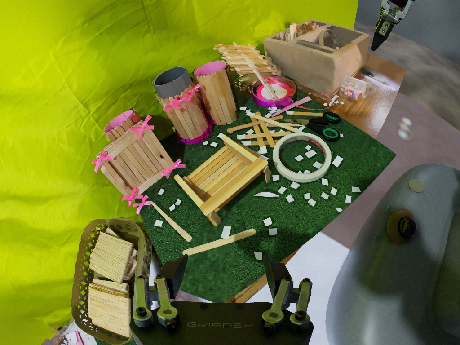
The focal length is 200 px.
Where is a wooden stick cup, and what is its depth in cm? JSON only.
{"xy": [189, 111], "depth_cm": 33.0}
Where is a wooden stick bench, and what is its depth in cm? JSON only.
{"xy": [218, 169], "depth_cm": 33.4}
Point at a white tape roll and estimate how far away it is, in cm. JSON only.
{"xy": [320, 173], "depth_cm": 28.0}
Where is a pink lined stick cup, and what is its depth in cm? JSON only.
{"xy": [212, 88], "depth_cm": 32.5}
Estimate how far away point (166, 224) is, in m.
0.302
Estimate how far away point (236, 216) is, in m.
0.285
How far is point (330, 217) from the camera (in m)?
0.250
